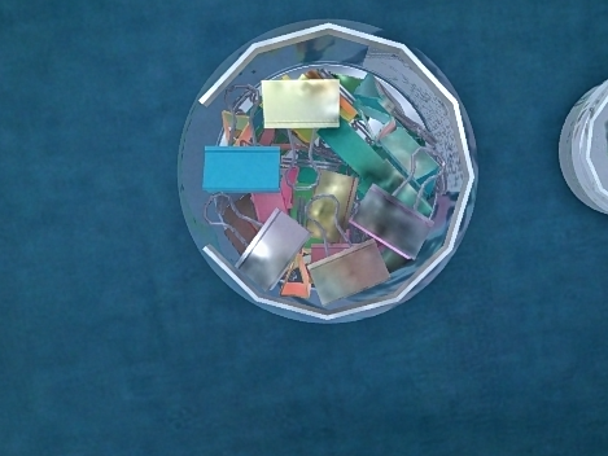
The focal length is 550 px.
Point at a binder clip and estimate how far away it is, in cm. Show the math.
Pixel: (237, 166)
Endpoints: (241, 84), (241, 193)
Span in pixels = 193 − 84 = 109 px
True span ≈ 3.8 cm
Distance = focal length × true span / span in pixels = 550 × 3.8 / 109 = 19.2 cm
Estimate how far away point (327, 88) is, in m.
0.18
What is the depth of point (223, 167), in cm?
18.5
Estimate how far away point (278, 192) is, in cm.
19.2
